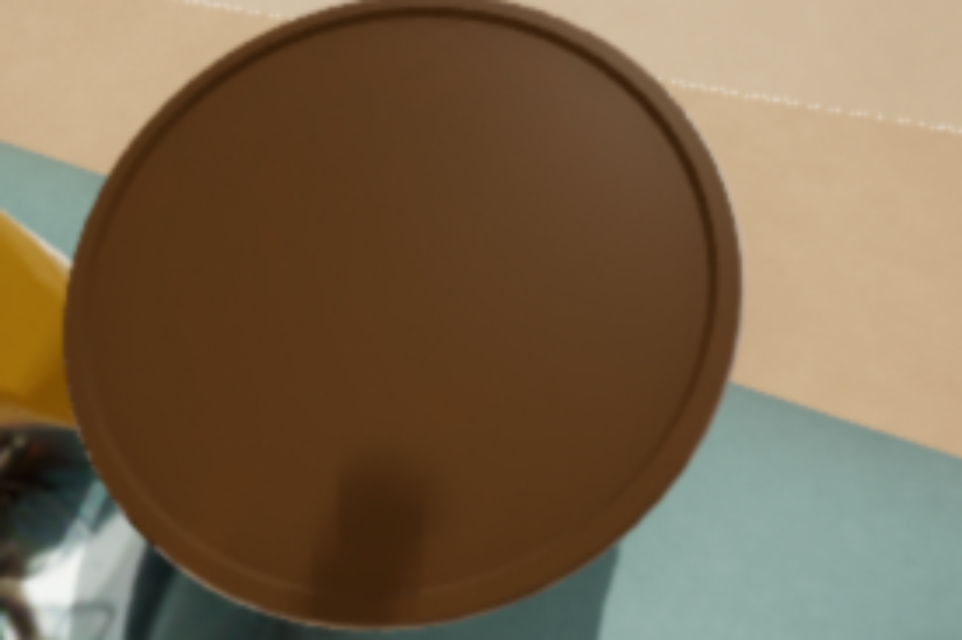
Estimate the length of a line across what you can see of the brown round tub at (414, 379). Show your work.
Actual size ≈ 11.4 cm
Edges: (62, 311), (745, 311)
Size in pixels = 745 − 62 = 683 px
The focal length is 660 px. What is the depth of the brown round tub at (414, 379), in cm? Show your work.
Distance = focal length × actual size / size in pixels = 660 × 11.4 / 683 = 11.0 cm
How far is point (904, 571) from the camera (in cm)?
12.6
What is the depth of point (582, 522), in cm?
9.4
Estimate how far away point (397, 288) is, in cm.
11.1
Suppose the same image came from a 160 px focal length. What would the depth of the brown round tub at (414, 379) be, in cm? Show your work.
Distance = focal length × actual size / size in pixels = 160 × 11.4 / 683 = 2.7 cm
